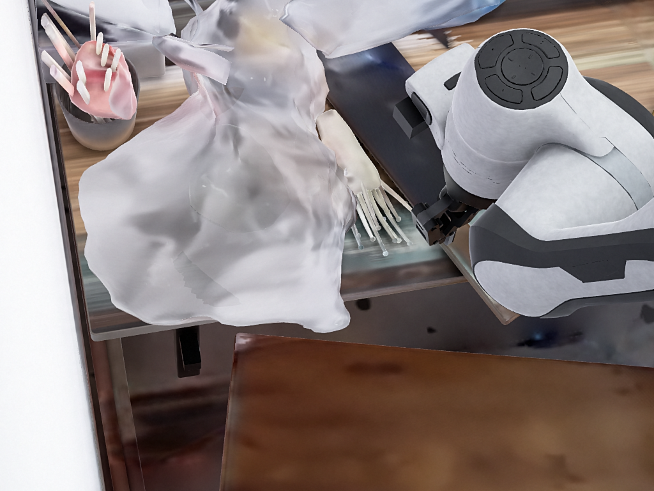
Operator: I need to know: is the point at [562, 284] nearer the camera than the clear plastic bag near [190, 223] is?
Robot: yes
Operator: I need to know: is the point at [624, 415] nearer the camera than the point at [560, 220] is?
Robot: no
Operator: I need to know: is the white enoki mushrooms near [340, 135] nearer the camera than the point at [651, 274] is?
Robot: no
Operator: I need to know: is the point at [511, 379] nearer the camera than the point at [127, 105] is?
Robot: no
